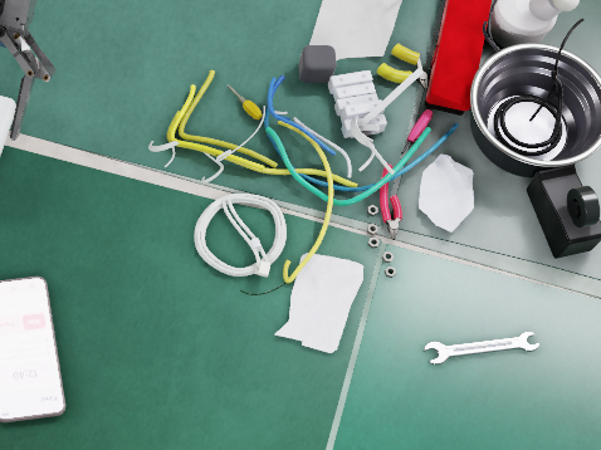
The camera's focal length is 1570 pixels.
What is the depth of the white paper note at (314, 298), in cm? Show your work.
Real size ≈ 6.8 cm
Edge pixels: (293, 290), (349, 311)
Size in the image = √((349 - 293)² + (311 - 290)²) = 60 px
Depth = focal length × real size / size in the image = 1570 × 6.8 / 60 = 177.9 cm
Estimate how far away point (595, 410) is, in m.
1.74
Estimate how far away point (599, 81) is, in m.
1.84
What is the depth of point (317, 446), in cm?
171.4
